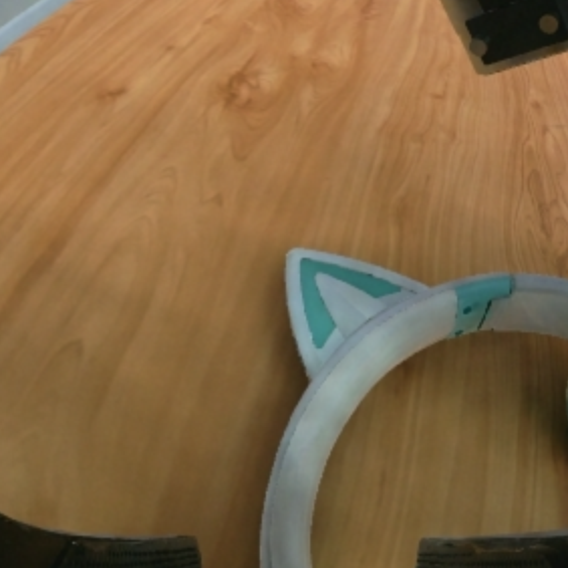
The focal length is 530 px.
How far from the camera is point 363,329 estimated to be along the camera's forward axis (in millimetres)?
164

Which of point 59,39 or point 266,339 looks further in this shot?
point 59,39

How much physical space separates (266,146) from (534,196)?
0.492 feet

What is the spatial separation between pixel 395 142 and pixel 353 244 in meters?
0.081

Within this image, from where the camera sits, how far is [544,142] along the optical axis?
30.0cm

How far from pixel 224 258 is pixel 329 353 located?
0.068 meters

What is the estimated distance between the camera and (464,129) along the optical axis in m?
0.290

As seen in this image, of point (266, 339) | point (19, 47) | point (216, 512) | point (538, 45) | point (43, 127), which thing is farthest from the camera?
point (19, 47)

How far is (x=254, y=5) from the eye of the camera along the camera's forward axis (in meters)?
0.339

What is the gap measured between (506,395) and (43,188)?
214 millimetres

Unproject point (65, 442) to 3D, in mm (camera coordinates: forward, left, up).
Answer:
(158, 71, -53)

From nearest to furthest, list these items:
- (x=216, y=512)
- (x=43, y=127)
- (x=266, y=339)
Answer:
(x=216, y=512) < (x=266, y=339) < (x=43, y=127)

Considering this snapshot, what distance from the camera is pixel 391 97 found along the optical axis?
0.970 ft

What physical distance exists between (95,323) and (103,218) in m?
0.050

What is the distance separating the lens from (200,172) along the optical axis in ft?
0.770

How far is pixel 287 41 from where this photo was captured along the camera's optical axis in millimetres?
315

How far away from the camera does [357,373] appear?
157 millimetres

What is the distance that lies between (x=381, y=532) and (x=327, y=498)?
0.021 metres

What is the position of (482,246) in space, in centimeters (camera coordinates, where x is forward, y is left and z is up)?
(23.7, -9.4, 1.6)

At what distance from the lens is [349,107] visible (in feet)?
0.925

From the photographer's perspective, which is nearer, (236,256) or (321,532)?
(321,532)

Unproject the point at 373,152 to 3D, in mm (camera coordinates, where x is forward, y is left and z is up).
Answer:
(263, -46, 68)

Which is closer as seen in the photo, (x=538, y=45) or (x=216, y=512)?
(x=538, y=45)
